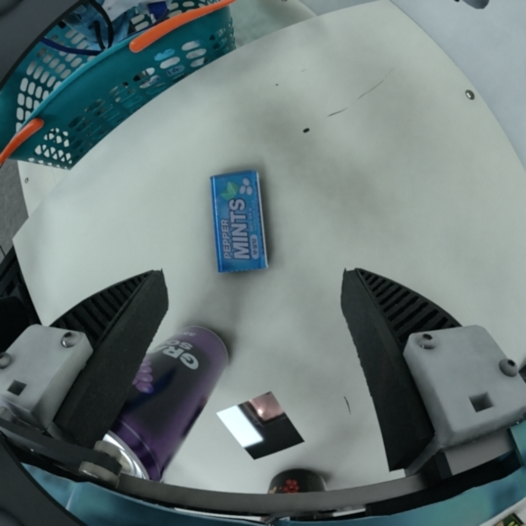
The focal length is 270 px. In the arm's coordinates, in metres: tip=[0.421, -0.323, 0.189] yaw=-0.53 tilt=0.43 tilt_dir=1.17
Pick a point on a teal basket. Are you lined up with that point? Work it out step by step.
Teal basket: pixel (62, 98)
Going straight down, the gripper lands at: (267, 274)
Error right in the picture ≈ -0.203 m
Error up in the picture ≈ 0.185 m
Picture right, in the arm's axes = (cos(yaw), sin(yaw)) = (cos(-0.53), sin(-0.53)) = (0.863, -0.506)
Picture up, in the arm's axes = (-sin(yaw), cos(yaw)) = (0.506, 0.863)
Move = error right × picture right + error up × picture up = -0.203 × (0.863, -0.506) + 0.185 × (0.506, 0.863) = (-0.082, 0.262) m
New position = tip + move = (0.421, -0.323) + (-0.082, 0.262) = (0.339, -0.061) m
Distance to move = √((-0.082)² + 0.262²) = 0.275 m
Lined up (within 0.02 m)? 0.275 ≥ 0.02, so no
